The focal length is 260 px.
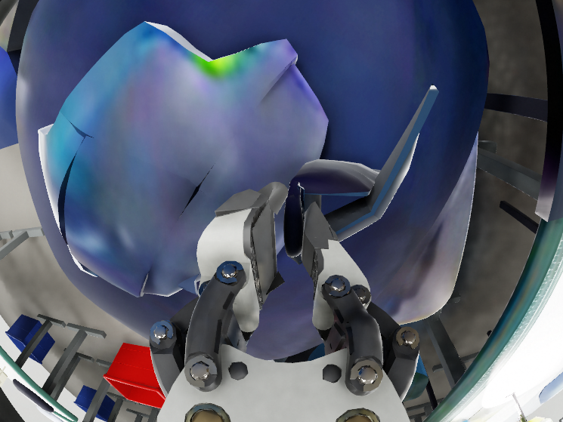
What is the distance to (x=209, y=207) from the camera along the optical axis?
0.172 m

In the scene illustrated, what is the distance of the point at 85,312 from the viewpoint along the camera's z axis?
51.82 inches

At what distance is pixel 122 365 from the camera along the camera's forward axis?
1.235 m

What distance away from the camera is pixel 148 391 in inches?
52.53

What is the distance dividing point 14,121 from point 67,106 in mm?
841

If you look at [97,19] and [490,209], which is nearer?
[97,19]

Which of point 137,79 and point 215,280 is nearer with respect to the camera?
point 215,280

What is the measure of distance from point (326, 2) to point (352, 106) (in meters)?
0.092

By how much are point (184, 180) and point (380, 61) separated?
0.596 ft

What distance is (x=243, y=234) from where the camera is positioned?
0.283ft

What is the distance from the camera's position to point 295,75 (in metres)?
0.170

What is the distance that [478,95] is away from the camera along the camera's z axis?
197mm

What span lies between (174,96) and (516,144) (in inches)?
49.42

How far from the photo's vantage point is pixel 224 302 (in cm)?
7.1

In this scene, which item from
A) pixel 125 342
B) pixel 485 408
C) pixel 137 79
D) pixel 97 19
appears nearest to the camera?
pixel 137 79

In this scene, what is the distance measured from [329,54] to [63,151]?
0.670 feet

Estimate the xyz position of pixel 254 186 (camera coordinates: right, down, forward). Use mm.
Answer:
(-19, -18, 182)

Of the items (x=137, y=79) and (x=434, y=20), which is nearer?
(x=137, y=79)

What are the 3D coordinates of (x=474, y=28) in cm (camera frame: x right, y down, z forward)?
(19.2, -18.4, 15.9)

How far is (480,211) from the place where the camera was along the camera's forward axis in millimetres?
891

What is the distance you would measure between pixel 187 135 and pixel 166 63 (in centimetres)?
5.2

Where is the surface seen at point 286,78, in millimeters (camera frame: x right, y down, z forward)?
(3, -95, 168)

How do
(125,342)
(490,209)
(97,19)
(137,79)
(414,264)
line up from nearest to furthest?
(137,79)
(97,19)
(414,264)
(490,209)
(125,342)
